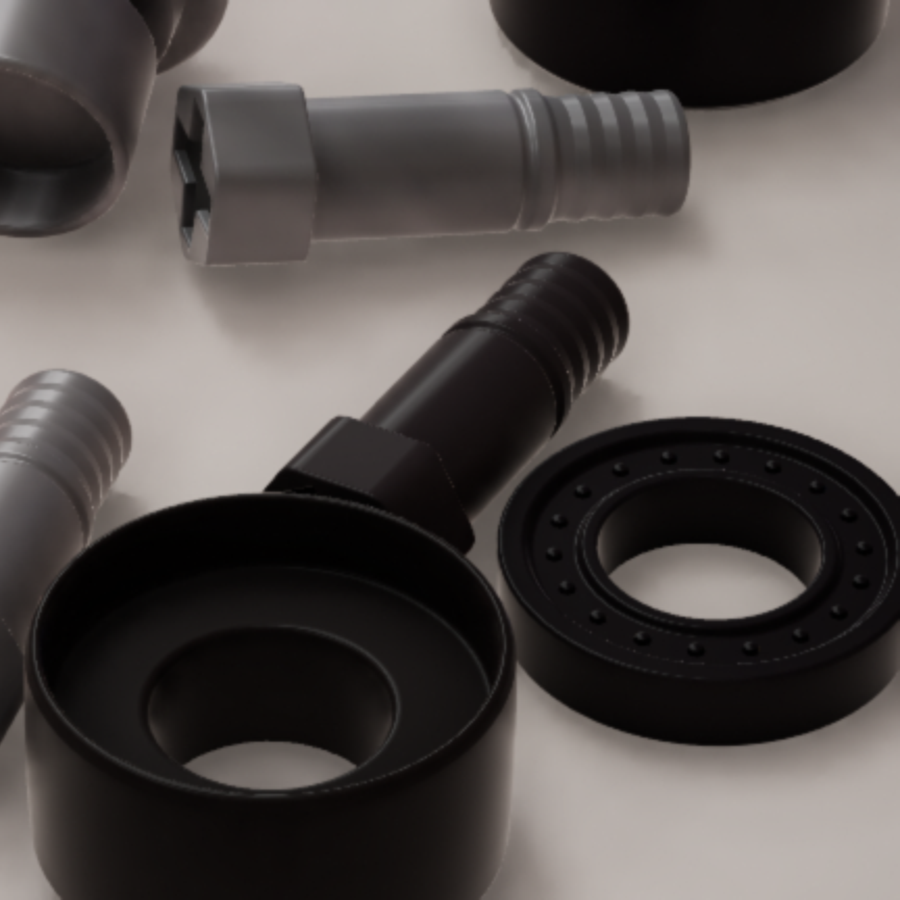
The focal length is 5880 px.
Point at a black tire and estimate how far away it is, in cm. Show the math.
Position in the image: (215, 582)
Edge pixels: (25, 695), (516, 695)
Apparent span = 516 − 25 = 491 px
Real span ≈ 4.4 cm
Depth = focal length × real span ÷ apparent span = 5880 × 4.4 ÷ 491 = 52.7 cm
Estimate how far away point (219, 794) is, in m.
0.519
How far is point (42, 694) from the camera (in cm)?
53.0
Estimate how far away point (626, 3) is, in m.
0.634
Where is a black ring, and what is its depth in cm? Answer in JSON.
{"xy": [730, 486], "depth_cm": 57.9}
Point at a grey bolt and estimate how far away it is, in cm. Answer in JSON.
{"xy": [7, 523], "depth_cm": 56.3}
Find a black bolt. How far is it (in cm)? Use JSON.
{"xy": [453, 398], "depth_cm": 57.6}
